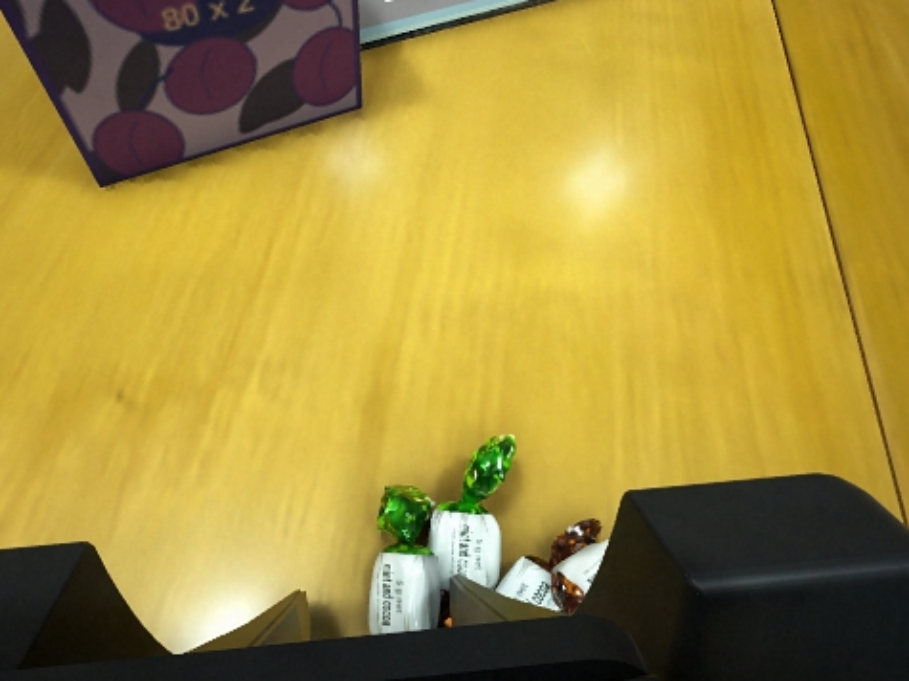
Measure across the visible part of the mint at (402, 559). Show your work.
Actual size ≈ 1.5 cm
Endpoints: (377, 559), (435, 559)
Size in pixels = 435 - 377 = 58 px
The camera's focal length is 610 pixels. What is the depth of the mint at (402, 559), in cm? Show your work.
Depth = focal length * actual size / size in pixels = 610 * 1.5 / 58 = 15.8 cm
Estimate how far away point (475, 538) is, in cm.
15.3
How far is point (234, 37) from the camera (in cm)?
21.4
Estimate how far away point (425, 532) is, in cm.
16.8
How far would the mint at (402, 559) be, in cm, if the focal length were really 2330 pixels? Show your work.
Depth = focal length * actual size / size in pixels = 2330 * 1.5 / 58 = 60.3 cm
